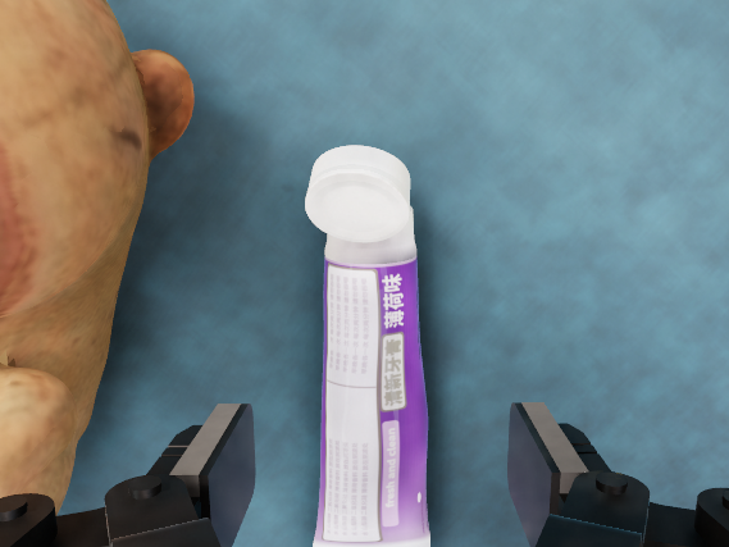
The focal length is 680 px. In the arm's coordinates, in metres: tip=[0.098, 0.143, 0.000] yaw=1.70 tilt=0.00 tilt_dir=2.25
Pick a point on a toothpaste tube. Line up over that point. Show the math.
Toothpaste tube: pixel (387, 495)
Where the gripper would land: (382, 340)
Error right in the picture ≈ 0.002 m
Error up in the picture ≈ -0.064 m
Picture right, in the arm's axes = (cos(yaw), sin(yaw)) = (cos(1.70), sin(1.70)) = (-0.129, 0.992)
Picture up, in the arm's axes = (-sin(yaw), cos(yaw)) = (-0.992, -0.129)
Move = error right × picture right + error up × picture up = 0.002 × (-0.129, 0.992) + (-0.064) × (-0.992, -0.129) = (0.063, 0.010) m
Goal = tip + move = (0.098, 0.143) + (0.063, 0.010) = (0.161, 0.153) m
Distance to move = √(0.063² + 0.010²) = 0.064 m
Lined up before the move (within 0.02 m)? 0.064 ≥ 0.02, so no
